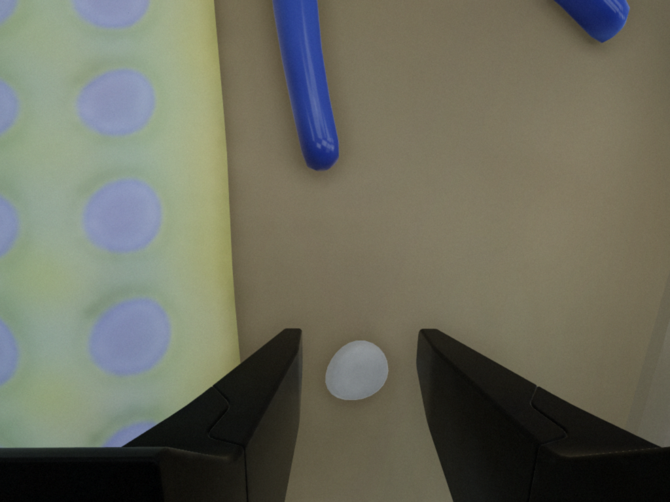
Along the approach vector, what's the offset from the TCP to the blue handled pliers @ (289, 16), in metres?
About 0.03 metres
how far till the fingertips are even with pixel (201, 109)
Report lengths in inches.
About 1 inch
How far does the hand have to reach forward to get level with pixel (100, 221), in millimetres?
About 14 millimetres
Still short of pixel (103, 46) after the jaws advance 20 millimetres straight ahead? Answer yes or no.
Yes
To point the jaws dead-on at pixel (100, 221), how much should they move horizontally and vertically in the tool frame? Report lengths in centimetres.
6 centimetres left; 3 centimetres up
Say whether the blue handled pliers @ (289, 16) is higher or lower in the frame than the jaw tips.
Higher
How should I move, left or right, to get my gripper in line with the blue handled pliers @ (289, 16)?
Left
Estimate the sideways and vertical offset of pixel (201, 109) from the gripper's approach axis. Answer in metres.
0.04 metres left; 0.05 metres up
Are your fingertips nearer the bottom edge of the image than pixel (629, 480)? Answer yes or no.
No
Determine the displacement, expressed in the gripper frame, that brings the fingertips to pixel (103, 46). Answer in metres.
0.07 metres left; 0.07 metres up; 0.03 metres forward
